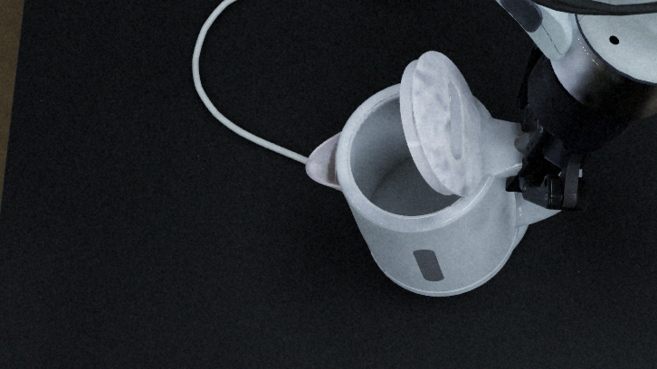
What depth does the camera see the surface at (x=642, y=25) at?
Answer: Its depth is about 57.0 centimeters.
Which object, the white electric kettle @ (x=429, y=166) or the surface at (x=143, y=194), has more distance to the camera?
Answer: The surface at (x=143, y=194) is deeper.
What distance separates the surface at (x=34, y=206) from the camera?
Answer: Its depth is about 108.8 centimeters.
